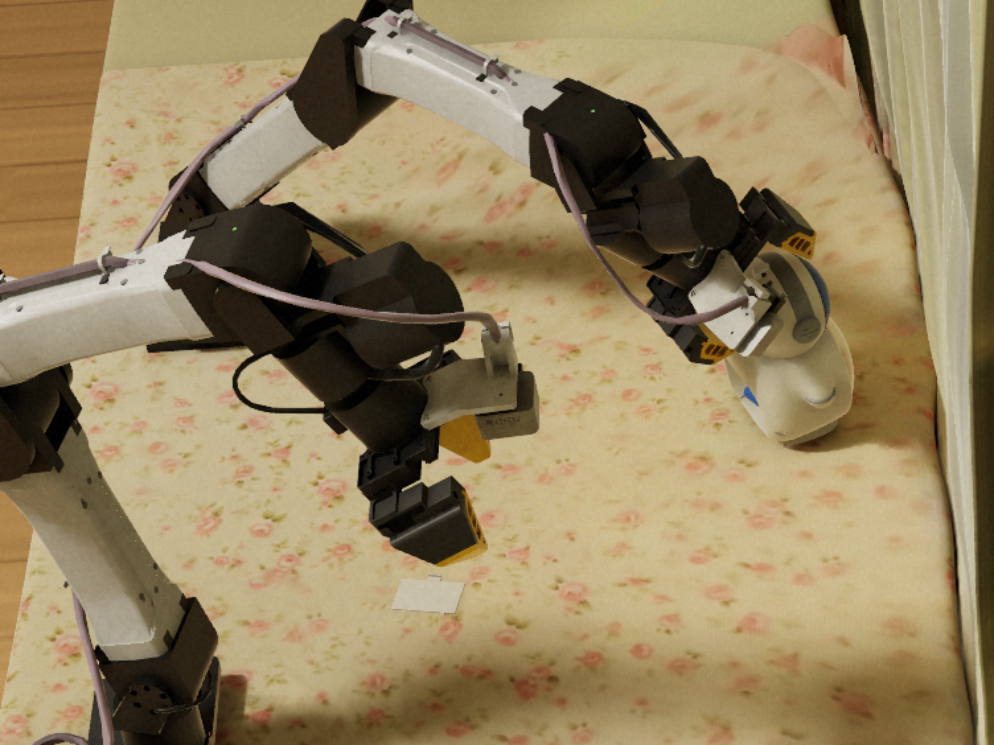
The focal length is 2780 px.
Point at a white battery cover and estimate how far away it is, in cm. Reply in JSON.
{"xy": [440, 600], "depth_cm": 236.6}
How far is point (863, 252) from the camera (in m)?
2.674
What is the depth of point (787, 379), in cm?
241.6
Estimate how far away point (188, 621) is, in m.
2.118
